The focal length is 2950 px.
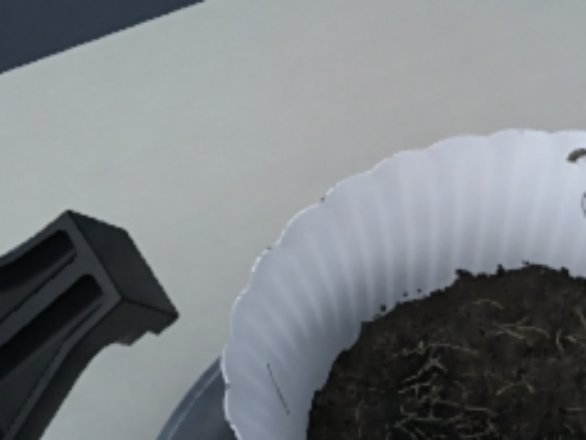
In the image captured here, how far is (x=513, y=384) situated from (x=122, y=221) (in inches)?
6.02

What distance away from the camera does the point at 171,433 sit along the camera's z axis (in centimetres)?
68.6

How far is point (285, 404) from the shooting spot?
2.033 feet

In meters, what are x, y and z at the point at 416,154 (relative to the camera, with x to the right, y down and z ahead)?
(0.027, -0.014, 0.642)

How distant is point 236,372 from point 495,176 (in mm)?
78

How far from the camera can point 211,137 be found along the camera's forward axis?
0.772 metres

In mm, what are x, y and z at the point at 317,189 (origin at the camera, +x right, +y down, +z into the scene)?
(6, -8, 756)

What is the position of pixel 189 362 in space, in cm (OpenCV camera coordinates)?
(-2.5, 3.5, 72.2)

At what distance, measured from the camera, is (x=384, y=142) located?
0.764 m

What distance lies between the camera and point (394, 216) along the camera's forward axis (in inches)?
25.30

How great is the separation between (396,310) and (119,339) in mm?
167

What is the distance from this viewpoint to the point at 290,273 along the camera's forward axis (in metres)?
0.630

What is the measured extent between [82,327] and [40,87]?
31.4 centimetres

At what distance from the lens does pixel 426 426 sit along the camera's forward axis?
0.635 m

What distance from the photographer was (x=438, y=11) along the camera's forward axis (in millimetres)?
794

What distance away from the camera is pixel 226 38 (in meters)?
0.796
